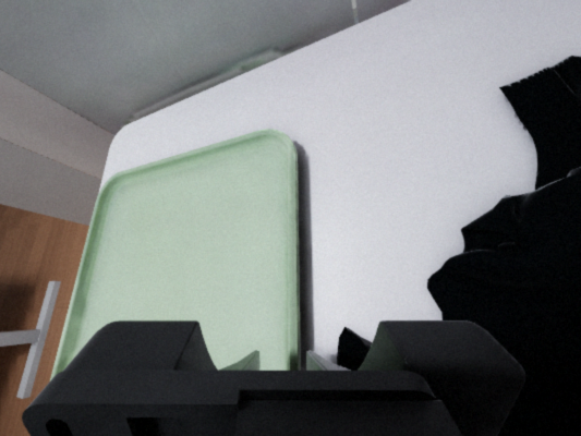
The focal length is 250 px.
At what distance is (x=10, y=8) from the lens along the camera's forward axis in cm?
22.3

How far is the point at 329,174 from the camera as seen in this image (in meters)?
0.20

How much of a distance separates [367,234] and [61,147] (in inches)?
26.58

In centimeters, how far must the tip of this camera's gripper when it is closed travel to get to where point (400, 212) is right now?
11.9

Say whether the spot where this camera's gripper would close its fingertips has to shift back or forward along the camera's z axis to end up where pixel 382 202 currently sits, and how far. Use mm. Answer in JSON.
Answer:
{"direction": "forward", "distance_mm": 32}

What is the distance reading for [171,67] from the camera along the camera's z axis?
29.4 cm

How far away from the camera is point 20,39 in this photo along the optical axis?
0.25 metres

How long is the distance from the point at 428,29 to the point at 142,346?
0.894 feet

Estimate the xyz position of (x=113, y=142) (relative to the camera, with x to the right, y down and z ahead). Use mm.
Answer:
(-257, -110, 343)

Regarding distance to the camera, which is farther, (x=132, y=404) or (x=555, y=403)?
(x=555, y=403)

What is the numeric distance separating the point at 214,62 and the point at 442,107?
0.25 meters

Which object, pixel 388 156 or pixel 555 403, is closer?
pixel 555 403

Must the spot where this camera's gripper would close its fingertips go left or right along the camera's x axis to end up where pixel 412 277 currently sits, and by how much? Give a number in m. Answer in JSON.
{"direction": "right", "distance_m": 0.080}

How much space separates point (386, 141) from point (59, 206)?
1.12m

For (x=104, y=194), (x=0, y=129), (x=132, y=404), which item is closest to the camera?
(x=132, y=404)

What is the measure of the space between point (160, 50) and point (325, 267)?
0.985 feet

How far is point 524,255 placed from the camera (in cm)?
12.5

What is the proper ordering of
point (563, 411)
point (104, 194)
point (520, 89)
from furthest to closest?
point (104, 194)
point (520, 89)
point (563, 411)

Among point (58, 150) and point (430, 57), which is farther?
point (58, 150)

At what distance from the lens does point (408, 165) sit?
18.1 cm

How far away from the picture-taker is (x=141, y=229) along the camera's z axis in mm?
263

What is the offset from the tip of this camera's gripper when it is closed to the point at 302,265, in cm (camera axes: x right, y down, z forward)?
(1.3, -4.7, 4.0)

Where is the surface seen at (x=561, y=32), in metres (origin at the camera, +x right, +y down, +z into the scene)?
(0.170, -0.117, 0.170)

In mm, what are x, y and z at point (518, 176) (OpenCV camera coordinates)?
(132, -25, 156)

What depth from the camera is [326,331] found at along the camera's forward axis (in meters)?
0.17

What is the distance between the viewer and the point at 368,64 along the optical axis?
0.712 ft

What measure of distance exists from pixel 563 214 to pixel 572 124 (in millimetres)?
71
